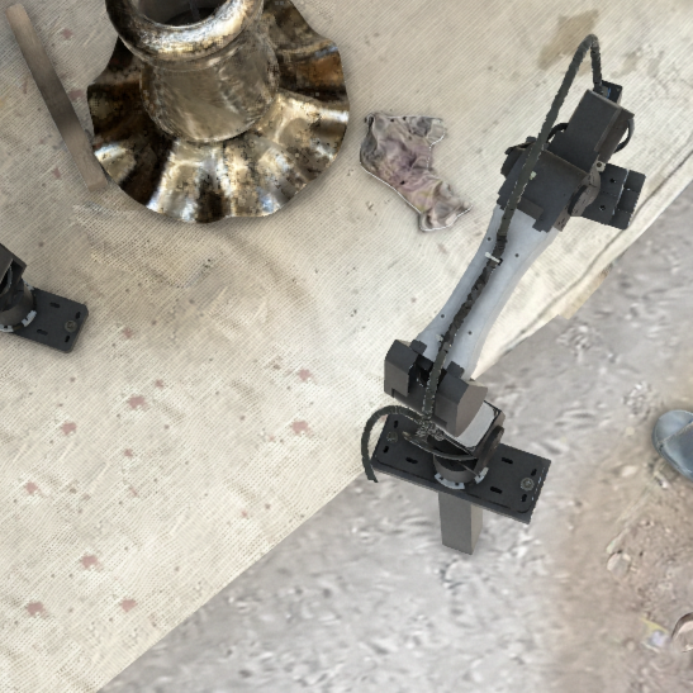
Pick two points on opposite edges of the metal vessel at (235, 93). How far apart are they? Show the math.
Actual span ≈ 35.3 cm
Edges: (86, 93), (347, 93)
Span in the image = 347 − 86 = 261 px
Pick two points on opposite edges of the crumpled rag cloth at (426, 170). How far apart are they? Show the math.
Actual span ≈ 19.0 cm
Edges: (370, 112), (466, 211)
Span in the image = √((466 − 370)² + (211 − 112)²) = 138 px
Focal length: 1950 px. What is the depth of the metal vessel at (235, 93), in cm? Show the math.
Distance = focal length × actual span / span in the image = 1950 × 35.3 / 261 = 263.7 cm
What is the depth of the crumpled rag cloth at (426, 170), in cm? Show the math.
Distance = focal length × actual span / span in the image = 1950 × 19.0 / 138 = 268.5 cm
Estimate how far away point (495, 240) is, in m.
1.959
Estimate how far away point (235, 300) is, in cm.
255.0
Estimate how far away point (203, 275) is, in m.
2.569
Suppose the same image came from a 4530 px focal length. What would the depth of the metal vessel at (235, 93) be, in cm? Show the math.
Distance = focal length × actual span / span in the image = 4530 × 35.3 / 261 = 612.7 cm
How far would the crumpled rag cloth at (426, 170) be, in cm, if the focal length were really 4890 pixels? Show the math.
Distance = focal length × actual span / span in the image = 4890 × 19.0 / 138 = 673.3 cm
